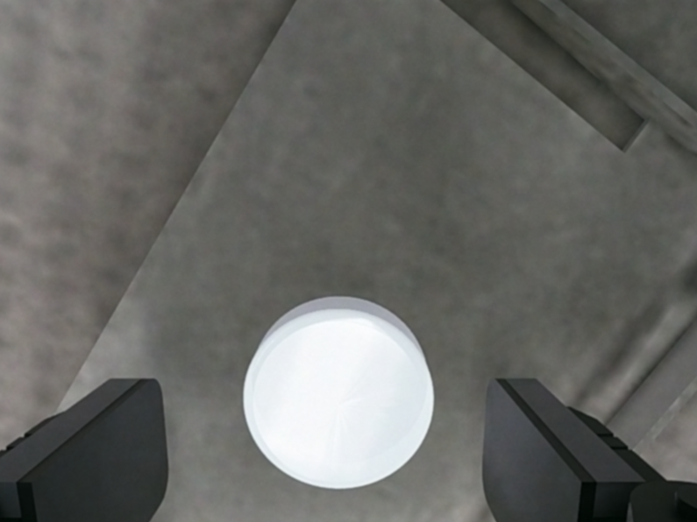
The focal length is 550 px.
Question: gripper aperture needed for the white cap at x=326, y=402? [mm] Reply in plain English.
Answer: Best guess: 36 mm.

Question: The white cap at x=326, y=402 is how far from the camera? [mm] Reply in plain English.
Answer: I'd say 105 mm.

